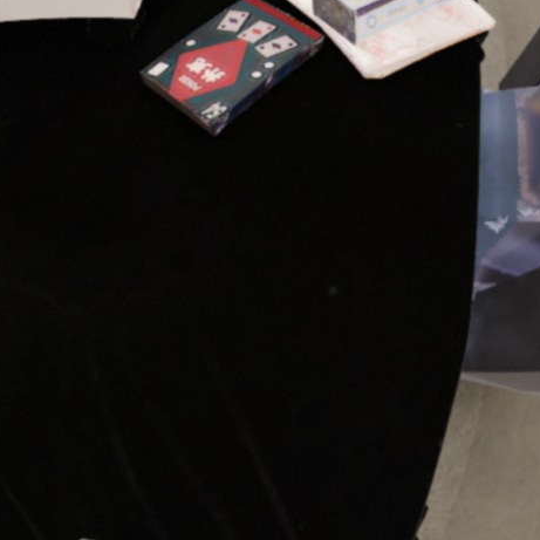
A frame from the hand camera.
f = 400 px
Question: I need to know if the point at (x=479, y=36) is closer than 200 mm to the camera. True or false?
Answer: false

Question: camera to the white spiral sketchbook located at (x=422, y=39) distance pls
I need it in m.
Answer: about 0.348 m

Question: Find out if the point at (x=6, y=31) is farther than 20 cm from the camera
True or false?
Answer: true

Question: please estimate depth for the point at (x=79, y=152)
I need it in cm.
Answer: about 32.8 cm

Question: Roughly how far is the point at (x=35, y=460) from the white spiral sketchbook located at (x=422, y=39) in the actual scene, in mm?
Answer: about 533 mm

